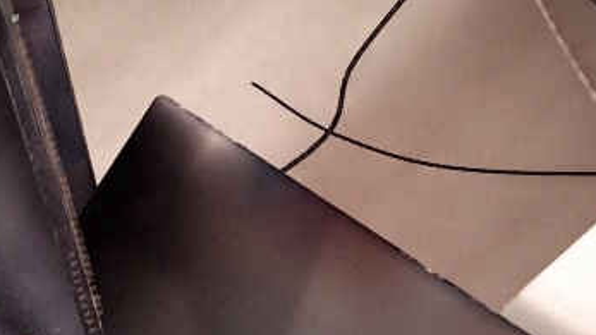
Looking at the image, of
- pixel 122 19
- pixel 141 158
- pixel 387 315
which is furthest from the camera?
pixel 122 19

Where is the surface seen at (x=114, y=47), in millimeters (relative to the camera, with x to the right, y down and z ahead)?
(-184, -120, 1307)

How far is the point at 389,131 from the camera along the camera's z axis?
115.1cm

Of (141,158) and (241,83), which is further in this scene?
(241,83)

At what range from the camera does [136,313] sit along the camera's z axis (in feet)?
0.947

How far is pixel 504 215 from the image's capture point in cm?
108.5

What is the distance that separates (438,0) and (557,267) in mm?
908

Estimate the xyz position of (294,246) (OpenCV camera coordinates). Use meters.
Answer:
(-0.001, 0.017, 0.277)

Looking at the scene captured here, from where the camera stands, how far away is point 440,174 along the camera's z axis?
1.119 m

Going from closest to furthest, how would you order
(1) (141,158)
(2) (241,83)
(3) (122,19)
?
(1) (141,158) → (2) (241,83) → (3) (122,19)

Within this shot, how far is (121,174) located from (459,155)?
2.739 ft

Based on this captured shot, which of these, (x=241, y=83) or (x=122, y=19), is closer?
(x=241, y=83)

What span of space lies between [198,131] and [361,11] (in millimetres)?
916

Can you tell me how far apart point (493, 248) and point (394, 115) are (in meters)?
0.153

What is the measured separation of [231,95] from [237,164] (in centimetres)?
94.7

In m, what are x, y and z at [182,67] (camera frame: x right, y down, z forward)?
(-0.111, -0.096, 1.264)

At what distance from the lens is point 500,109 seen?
111.3cm

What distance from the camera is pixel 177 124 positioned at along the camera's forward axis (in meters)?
0.298

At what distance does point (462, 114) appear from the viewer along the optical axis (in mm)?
1126

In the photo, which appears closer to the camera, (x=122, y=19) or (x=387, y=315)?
(x=387, y=315)

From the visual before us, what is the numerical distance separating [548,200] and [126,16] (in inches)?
18.87

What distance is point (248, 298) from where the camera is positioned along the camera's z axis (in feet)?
0.912

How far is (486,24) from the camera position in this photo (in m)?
1.141
